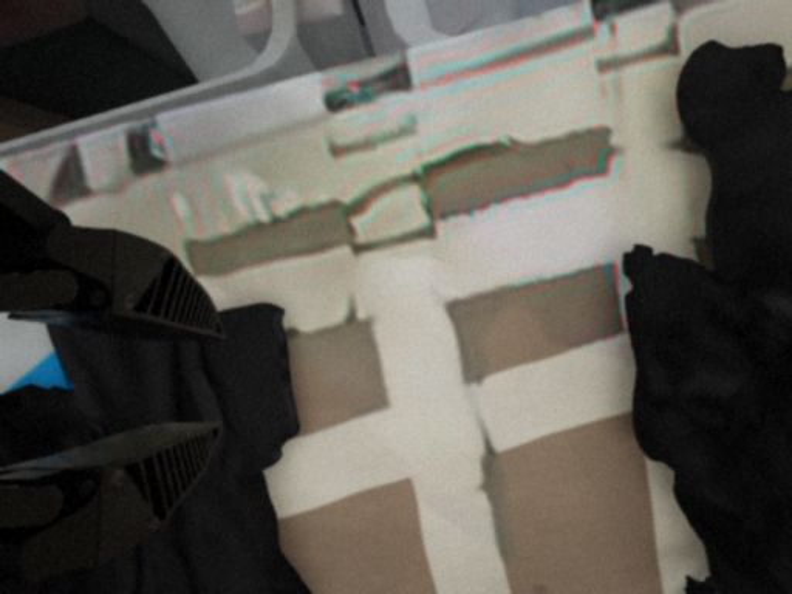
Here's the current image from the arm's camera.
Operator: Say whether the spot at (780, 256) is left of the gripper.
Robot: No.
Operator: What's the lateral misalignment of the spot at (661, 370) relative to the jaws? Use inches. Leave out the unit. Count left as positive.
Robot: -8.1
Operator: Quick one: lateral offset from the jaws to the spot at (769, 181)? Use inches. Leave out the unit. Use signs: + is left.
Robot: -9.8
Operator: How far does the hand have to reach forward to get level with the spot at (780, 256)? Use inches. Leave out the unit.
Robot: 2.7
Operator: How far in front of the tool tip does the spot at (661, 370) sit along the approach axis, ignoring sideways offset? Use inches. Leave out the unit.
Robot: 3.3
